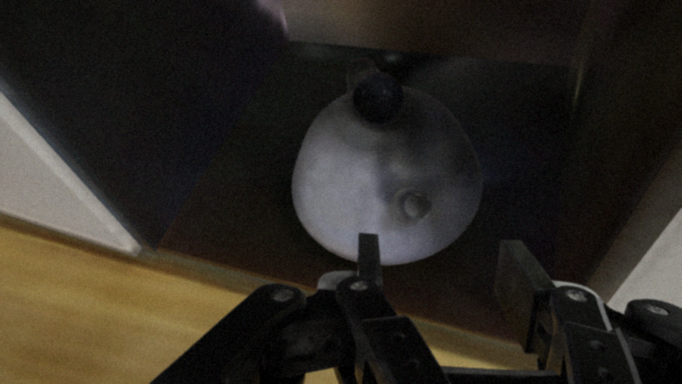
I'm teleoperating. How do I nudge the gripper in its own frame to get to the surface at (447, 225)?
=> right: 2.7 cm, down: 2.8 cm, forward: 11.1 cm
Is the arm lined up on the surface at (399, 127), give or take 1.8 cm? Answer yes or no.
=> no
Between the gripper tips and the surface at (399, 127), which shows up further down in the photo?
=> the gripper tips
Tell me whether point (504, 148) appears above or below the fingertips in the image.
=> above
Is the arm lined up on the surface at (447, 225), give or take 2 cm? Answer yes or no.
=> no
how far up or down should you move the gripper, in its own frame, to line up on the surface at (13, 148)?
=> up: 2.0 cm
